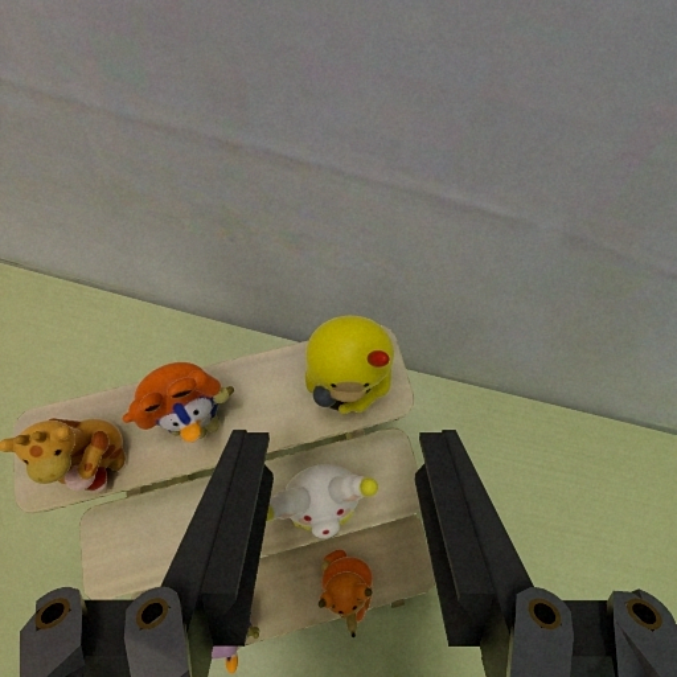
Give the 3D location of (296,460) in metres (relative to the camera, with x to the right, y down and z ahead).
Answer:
(-0.025, 0.074, 0.259)

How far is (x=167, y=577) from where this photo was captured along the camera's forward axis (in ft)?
0.317

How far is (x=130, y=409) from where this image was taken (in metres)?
0.176

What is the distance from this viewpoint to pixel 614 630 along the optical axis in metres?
0.083

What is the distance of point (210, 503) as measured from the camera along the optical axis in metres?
0.115

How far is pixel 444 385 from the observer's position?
1.219 ft

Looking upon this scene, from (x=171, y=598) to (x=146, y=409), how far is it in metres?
0.092

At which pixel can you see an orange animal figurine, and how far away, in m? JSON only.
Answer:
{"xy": [355, 582], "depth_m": 0.245}

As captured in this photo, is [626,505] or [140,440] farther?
[626,505]

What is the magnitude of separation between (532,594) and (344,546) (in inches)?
8.85

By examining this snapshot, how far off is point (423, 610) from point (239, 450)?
10.62 inches

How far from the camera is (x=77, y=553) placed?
1.093 ft

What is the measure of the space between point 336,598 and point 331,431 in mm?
103

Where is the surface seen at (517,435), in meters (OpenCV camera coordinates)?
(0.150, 0.081, 0.359)

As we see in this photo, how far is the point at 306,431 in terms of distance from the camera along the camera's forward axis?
21.5 centimetres

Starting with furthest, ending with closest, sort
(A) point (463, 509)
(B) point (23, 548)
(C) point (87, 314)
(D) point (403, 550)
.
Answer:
(C) point (87, 314) → (B) point (23, 548) → (D) point (403, 550) → (A) point (463, 509)

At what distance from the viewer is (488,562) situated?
10.0 cm

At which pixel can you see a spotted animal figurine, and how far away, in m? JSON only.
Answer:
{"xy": [64, 462], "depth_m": 0.169}

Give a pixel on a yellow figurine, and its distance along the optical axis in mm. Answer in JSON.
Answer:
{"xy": [360, 376], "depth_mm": 175}

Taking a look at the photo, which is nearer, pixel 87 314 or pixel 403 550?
pixel 403 550
